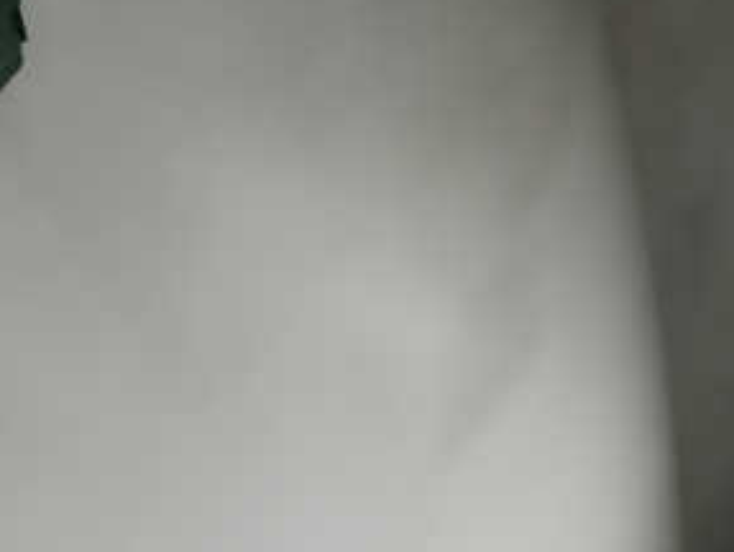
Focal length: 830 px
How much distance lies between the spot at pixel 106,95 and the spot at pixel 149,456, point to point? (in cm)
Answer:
The spot at pixel 106,95 and the spot at pixel 149,456 are 42.7 cm apart.
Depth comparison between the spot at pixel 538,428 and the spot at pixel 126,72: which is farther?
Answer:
As for the spot at pixel 538,428 and the spot at pixel 126,72, the farther away is the spot at pixel 538,428.
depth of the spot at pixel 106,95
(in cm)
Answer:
The spot at pixel 106,95 sits 77.8 cm from the camera.
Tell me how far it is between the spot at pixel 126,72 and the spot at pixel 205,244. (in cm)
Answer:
The direct distance between the spot at pixel 126,72 and the spot at pixel 205,244 works out to 22.1 cm.
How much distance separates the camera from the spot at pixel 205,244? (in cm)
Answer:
In this image, the depth of the spot at pixel 205,244 is roughly 91.6 cm.
